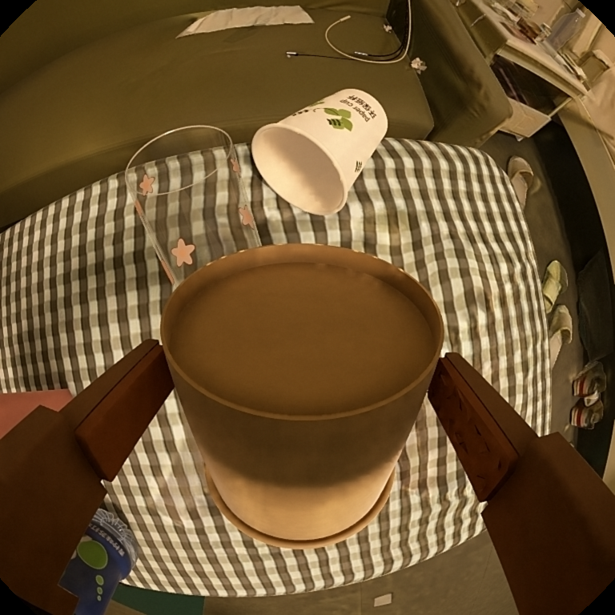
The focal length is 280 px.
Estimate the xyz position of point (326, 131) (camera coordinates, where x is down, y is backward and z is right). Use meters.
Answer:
(-0.098, -0.136, 0.010)

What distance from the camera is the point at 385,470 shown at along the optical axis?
0.221 feet

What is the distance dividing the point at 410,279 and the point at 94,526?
0.272m

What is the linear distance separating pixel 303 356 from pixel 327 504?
0.140 ft

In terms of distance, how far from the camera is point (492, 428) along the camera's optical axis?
0.038m

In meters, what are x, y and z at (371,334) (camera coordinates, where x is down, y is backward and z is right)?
(0.007, -0.070, 0.016)

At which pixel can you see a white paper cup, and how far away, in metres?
(302, 151), 0.195 metres

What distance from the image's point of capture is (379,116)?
162mm

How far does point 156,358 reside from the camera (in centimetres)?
5.8

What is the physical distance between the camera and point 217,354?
63 millimetres

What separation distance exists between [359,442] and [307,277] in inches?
2.30

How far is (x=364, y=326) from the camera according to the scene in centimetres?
7.3

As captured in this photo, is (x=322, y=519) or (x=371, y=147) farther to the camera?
(x=371, y=147)

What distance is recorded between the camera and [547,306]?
0.740 meters

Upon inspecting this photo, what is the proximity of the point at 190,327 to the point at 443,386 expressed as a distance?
6.4cm

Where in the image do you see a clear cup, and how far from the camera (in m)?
(189, 231), 0.129 m

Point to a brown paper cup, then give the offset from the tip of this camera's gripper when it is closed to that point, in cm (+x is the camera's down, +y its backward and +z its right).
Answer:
(333, 374), offset (-0.2, 0.7, 0.8)

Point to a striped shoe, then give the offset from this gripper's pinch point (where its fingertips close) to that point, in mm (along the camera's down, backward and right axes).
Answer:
[587, 420], offset (429, -591, 1109)

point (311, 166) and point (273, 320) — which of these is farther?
point (311, 166)

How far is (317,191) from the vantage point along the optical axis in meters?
0.197
